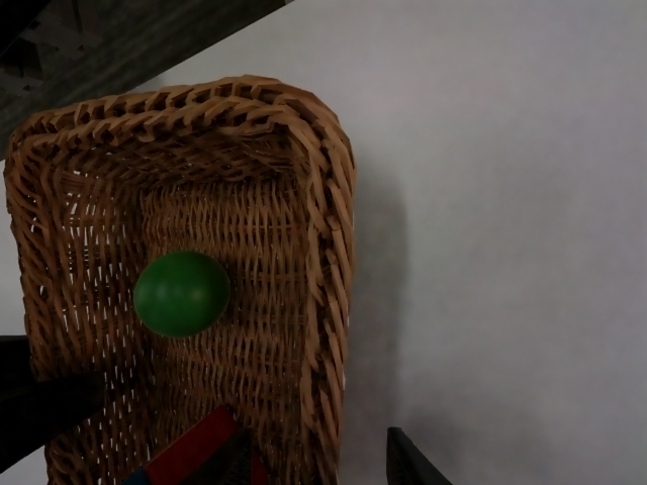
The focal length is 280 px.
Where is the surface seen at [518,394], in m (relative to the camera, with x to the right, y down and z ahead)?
(0.092, 0.072, 0.130)

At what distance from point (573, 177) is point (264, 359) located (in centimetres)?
17.2

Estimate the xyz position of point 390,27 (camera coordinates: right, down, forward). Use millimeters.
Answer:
(32, -103, 132)

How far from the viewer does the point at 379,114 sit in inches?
5.46

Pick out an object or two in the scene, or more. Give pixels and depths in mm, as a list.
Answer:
- brown wicker basket (236, 131): 98 mm
- green ball (191, 296): 124 mm

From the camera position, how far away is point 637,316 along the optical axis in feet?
0.364

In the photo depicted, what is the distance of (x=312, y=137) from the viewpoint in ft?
0.272

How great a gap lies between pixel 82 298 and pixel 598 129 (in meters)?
0.276

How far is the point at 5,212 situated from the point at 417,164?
405 mm

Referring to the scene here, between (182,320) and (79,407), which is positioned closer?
(182,320)

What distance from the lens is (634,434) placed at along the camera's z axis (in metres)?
0.116

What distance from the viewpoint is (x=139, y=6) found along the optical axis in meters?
1.158

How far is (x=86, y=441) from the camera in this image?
17.7 cm

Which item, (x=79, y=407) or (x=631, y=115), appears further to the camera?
(x=79, y=407)

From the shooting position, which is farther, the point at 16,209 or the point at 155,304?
the point at 16,209

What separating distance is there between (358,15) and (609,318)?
0.583 ft

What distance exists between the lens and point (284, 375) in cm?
15.9

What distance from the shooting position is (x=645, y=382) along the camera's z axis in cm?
11.2
